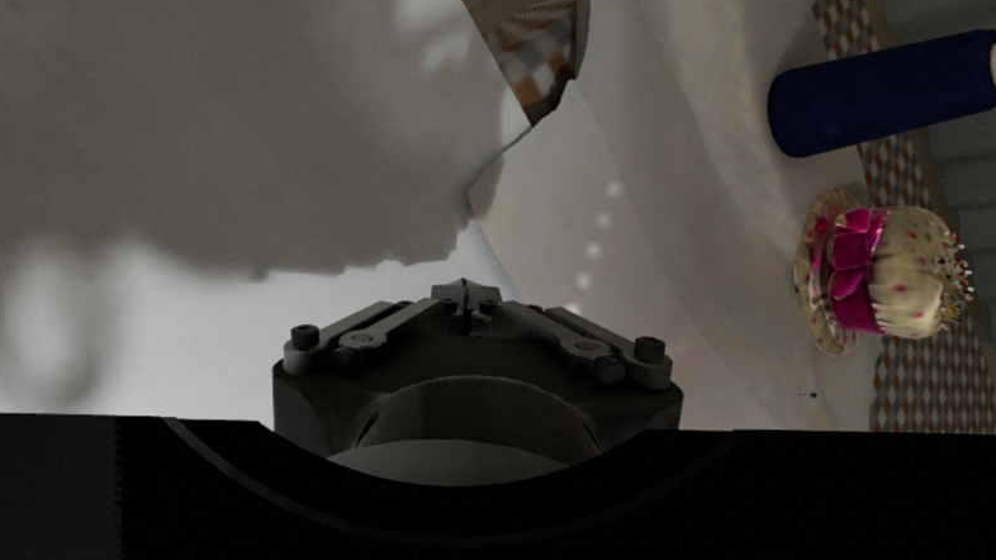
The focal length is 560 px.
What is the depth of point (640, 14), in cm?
35.3
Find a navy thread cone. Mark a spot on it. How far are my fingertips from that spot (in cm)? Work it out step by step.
Where the fingertips would meet: at (463, 283), depth ~ 24.3 cm
Navy thread cone: at (816, 93), depth ~ 34.7 cm
Forward = object depth - fingertip depth = 34.7 - 24.3 = 10.4 cm
Right of the fingertips ~ 22.6 cm
Down from the fingertips ~ -11.2 cm
Distance = sqrt(forward**2 + right**2 + down**2) = sqrt(10.4**2 + 22.6**2 + (-11.2)**2) = 27.3 cm
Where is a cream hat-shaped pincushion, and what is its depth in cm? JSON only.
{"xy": [836, 265], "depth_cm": 36.5}
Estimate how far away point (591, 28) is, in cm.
31.2
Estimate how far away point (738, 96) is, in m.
0.366
